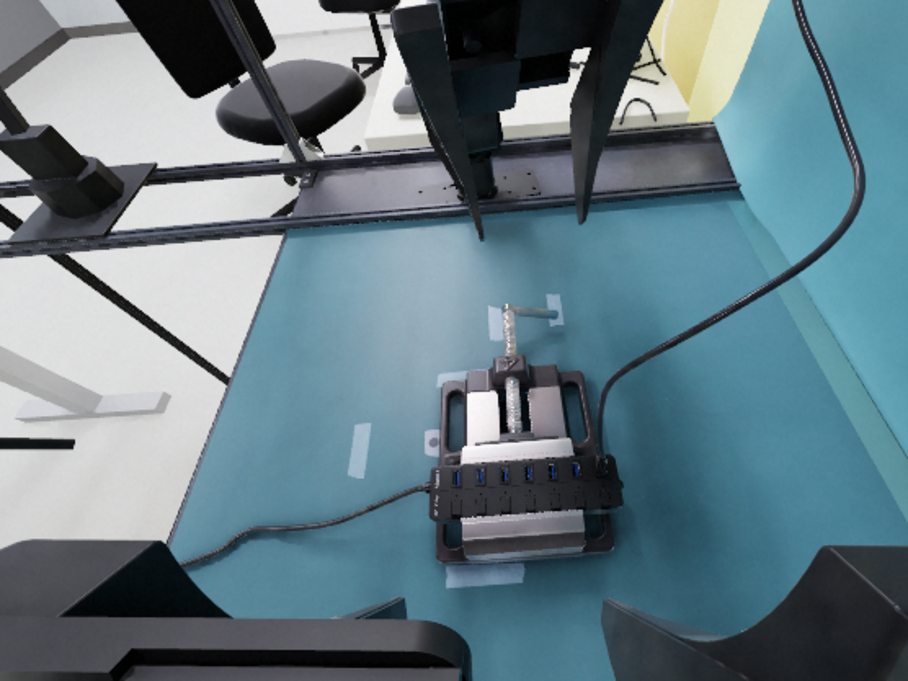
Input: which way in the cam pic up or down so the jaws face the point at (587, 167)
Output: Up.
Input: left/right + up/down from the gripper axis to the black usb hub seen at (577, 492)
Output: Right: 58 mm; down: 68 mm.
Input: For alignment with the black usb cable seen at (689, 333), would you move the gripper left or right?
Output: Right.
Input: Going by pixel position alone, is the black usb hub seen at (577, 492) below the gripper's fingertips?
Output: No.
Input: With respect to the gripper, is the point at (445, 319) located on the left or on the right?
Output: Left.
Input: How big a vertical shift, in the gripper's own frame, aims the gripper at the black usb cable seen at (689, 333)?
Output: Up: 93 mm.
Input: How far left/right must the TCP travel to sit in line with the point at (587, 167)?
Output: Right: 48 mm.
